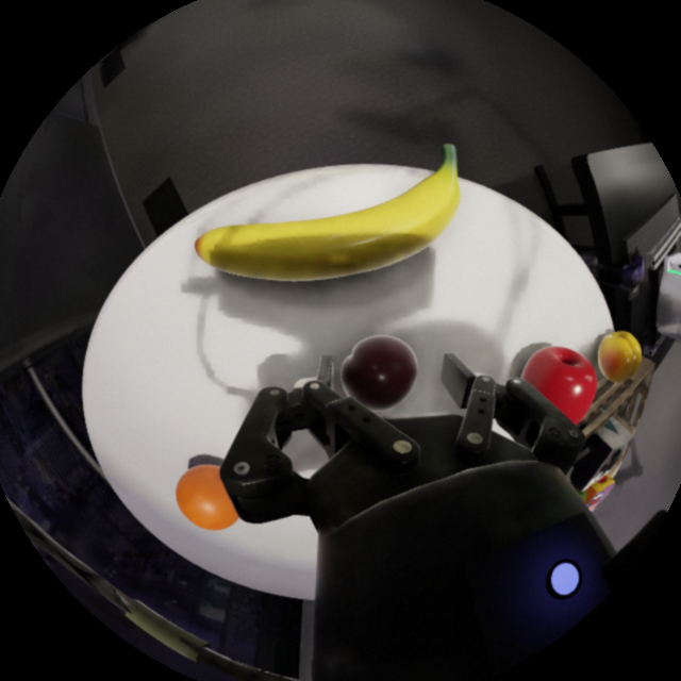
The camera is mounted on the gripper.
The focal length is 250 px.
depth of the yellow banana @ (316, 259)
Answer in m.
0.129 m
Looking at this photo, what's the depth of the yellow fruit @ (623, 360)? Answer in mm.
147 mm
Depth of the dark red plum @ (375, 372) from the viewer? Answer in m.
0.139 m
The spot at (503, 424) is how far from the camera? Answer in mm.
114 mm
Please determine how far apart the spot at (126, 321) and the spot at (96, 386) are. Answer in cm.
11.8 cm
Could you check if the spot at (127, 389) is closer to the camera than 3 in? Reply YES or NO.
NO
